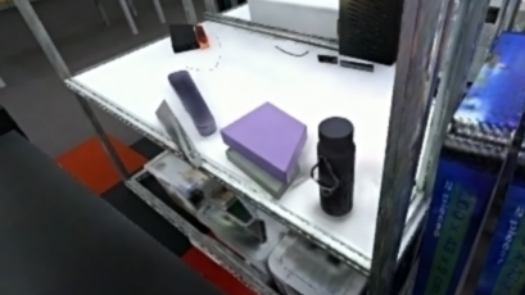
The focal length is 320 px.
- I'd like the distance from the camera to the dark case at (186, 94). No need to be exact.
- Measured from the camera, the dark case at (186, 94) is 114 centimetres away.
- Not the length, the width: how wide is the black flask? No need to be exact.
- Measured across, the black flask comes to 8 centimetres.
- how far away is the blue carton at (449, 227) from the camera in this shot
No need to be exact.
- In camera coordinates, the blue carton at (449, 227) has a depth of 62 centimetres.
